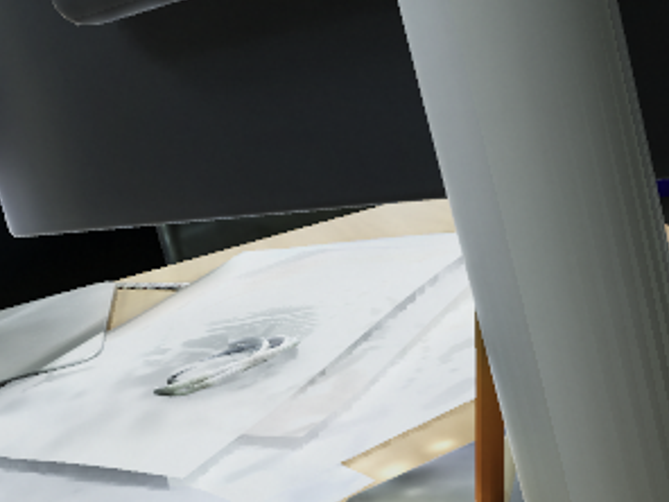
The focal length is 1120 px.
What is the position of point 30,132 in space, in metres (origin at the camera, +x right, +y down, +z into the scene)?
(-0.097, -0.038, 0.350)

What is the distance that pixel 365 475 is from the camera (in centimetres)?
42.3

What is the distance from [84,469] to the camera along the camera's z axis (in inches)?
19.48

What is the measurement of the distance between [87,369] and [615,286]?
464mm

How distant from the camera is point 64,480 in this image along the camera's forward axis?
1.598ft

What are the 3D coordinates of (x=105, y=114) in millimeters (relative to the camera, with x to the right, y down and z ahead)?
(-68, -40, 324)

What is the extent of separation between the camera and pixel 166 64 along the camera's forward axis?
30.1 cm

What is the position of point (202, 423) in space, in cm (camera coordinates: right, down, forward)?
(-5.9, 7.8, 49.9)

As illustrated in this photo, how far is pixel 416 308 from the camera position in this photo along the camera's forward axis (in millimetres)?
591

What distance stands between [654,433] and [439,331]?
1.137 ft

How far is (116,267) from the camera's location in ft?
3.715

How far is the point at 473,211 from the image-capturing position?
8.42 inches

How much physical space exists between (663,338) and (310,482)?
0.234 meters

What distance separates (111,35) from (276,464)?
0.675 ft

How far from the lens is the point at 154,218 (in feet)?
1.071

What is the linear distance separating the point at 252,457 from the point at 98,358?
8.35 inches

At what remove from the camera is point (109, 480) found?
475 millimetres
